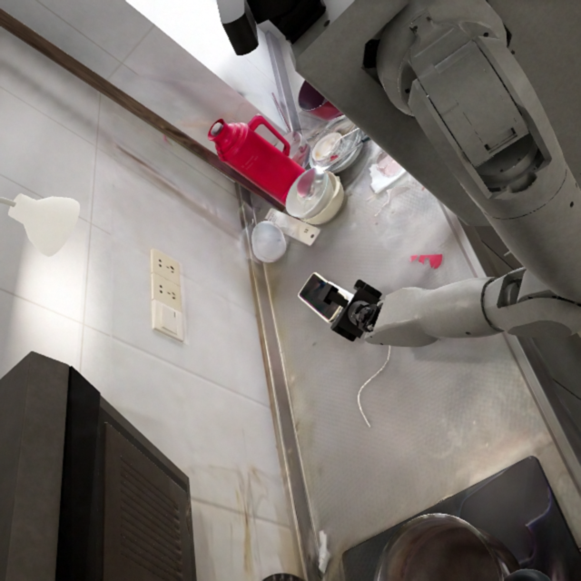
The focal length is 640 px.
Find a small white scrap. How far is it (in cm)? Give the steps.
Pixel: (322, 555)
Endpoints: (324, 531), (324, 572)
Apparent size = 572 - 531 = 41 px
Real size ≈ 8.3 cm
Distance = focal length * real size / apparent size = 640 * 8.3 / 41 = 129.6 cm
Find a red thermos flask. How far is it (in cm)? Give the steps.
Pixel: (264, 169)
Endpoints: (217, 120), (297, 178)
Apparent size = sqrt((297 - 217)^2 + (178 - 120)^2) = 99 px
Real size ≈ 28.3 cm
Distance = focal length * real size / apparent size = 640 * 28.3 / 99 = 182.9 cm
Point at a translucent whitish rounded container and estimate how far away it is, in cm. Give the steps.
Pixel: (267, 248)
Endpoints: (268, 220), (268, 262)
Apparent size = 262 - 220 = 42 px
Real size ≈ 12.7 cm
Distance = focal length * real size / apparent size = 640 * 12.7 / 42 = 193.5 cm
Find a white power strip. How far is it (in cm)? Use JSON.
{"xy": [299, 231], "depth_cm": 188.9}
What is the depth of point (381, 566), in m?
1.05
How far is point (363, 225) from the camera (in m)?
1.70
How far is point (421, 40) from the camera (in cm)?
71.7
